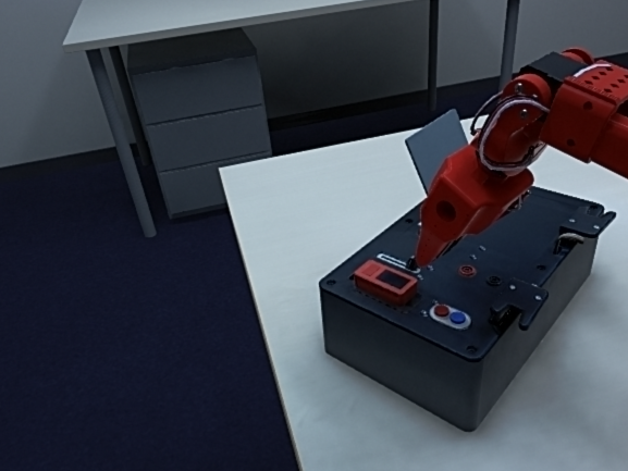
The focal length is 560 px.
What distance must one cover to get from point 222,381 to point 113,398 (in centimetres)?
28.5

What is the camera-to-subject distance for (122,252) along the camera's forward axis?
2039mm

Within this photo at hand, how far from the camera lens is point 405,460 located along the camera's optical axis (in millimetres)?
414

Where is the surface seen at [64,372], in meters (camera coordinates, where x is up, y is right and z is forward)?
(-0.383, -0.694, 1.555)

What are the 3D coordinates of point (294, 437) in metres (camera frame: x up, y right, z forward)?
(-0.162, -0.016, 0.441)

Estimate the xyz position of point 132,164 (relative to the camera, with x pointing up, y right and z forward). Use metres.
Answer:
(0.245, -0.631, 1.949)

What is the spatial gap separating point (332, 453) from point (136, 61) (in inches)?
69.10

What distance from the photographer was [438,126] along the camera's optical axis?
0.533 meters

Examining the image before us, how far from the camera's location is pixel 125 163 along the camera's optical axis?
6.357ft

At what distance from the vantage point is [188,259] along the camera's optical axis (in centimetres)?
196.4

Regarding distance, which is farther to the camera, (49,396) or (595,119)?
(49,396)

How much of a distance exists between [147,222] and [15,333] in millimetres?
580

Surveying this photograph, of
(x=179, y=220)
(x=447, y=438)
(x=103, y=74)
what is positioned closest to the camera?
(x=447, y=438)

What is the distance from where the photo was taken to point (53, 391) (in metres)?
1.501

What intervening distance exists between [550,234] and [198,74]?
5.247 ft

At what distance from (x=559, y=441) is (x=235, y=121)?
1744 mm

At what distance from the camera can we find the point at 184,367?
5.012 ft

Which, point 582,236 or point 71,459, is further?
point 71,459

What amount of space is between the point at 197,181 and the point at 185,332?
0.654 metres

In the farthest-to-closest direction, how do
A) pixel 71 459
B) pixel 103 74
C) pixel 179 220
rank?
pixel 179 220, pixel 103 74, pixel 71 459

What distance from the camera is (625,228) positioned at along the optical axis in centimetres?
63.3

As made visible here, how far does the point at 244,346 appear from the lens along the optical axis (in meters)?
1.572

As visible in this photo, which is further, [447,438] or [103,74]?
[103,74]
